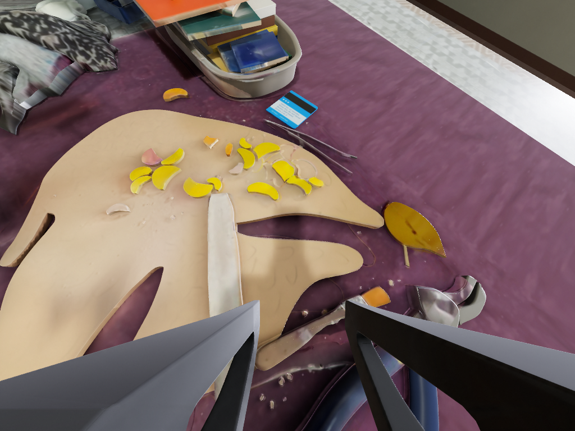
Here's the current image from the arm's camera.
How much is the distance from the long flat whitish strip @ (225,243) to the grey plastic tray @ (272,83) (centimeters)? Round it. Leave out the unit.
Answer:
22
Looking at this photo, is the yellow slab @ (214,46) or the spot at (317,198) farther from where the picture was taken?
Answer:
yellow slab @ (214,46)
Estimate the distance from the camera to the grey plastic tray @ (272,83). Answer in centimeters. Round it. Leave out the unit.
Answer:
24
